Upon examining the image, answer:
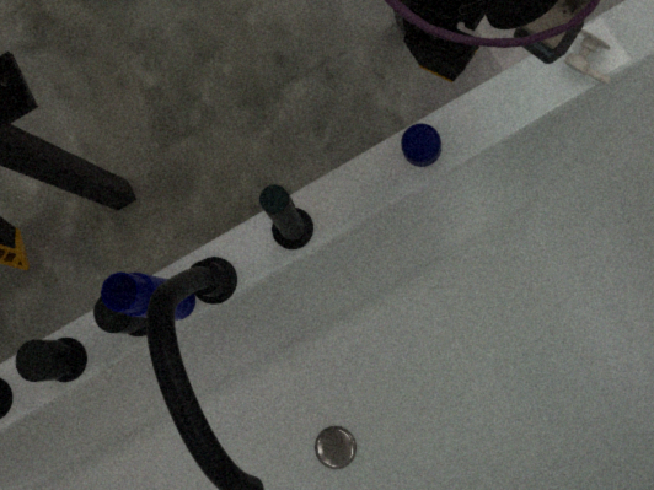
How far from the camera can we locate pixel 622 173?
123.6 centimetres

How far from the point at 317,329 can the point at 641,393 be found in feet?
1.655

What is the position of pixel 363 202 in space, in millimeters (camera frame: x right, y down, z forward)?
(41, -49, 1008)

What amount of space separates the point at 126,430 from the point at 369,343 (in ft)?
1.355

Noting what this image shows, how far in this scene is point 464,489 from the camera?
1.421 meters

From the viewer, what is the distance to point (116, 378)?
1095 mm

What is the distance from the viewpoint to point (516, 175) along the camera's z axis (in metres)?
1.173

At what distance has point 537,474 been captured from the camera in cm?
140.7

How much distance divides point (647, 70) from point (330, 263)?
43.4 cm

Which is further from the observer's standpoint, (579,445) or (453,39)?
(579,445)

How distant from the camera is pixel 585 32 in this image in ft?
3.125

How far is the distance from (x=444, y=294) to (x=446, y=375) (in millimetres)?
129

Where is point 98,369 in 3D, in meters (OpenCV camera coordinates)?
(-0.263, 0.142, 1.034)

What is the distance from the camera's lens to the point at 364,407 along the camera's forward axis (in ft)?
4.786

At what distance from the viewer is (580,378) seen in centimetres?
141.2
